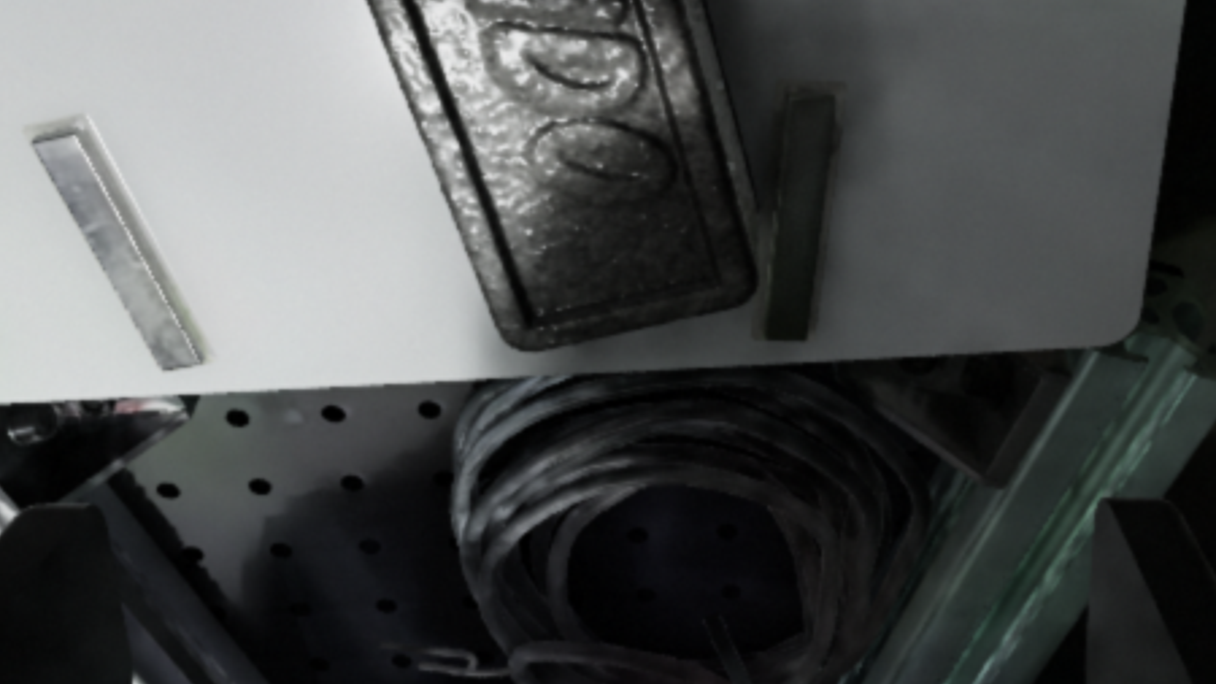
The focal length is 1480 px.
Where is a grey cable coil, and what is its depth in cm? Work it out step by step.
Pixel: (566, 652)
Edges: (454, 481), (883, 626)
Size in pixels = √((883 − 454)² + (626 − 481)²) = 453 px
Real size ≈ 12.5 cm
Distance = focal length × real size / size in pixels = 1480 × 12.5 / 453 = 40.8 cm
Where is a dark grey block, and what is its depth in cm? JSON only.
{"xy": [528, 93], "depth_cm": 24.9}
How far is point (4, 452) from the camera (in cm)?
35.3
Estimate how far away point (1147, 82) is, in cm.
28.2
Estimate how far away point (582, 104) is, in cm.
25.1
